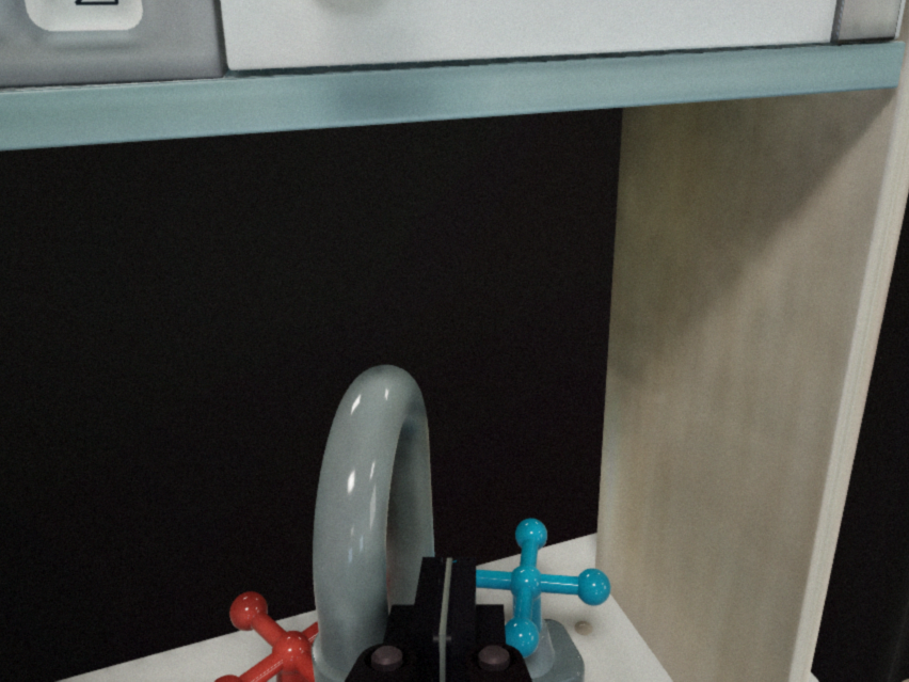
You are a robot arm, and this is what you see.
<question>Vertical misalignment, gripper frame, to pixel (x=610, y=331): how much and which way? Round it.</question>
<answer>up: 2in</answer>
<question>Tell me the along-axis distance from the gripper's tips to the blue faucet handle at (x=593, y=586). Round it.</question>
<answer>3in</answer>
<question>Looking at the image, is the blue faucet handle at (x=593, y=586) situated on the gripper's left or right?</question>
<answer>right</answer>
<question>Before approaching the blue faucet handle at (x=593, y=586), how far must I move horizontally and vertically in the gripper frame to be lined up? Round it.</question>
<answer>right: 2in, then down: 1in</answer>
